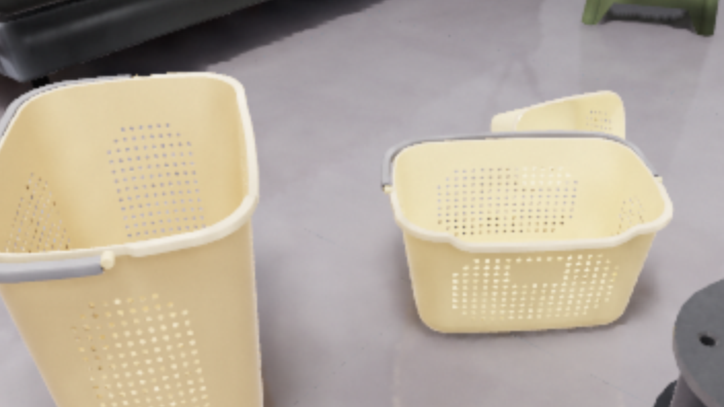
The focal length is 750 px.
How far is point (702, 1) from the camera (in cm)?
183.6
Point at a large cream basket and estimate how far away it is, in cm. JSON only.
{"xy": [138, 346], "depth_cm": 64.1}
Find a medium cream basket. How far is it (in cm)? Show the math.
Position in the image: (490, 278)
Edge pixels: (403, 236), (666, 224)
Size in the image = sqrt((666 - 403)^2 + (236 - 224)^2) = 263 px
Real size ≈ 30.4 cm
Depth = focal length * real size / size in the image = 750 * 30.4 / 263 = 86.7 cm
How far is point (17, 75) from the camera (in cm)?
128.9
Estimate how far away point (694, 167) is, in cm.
133.7
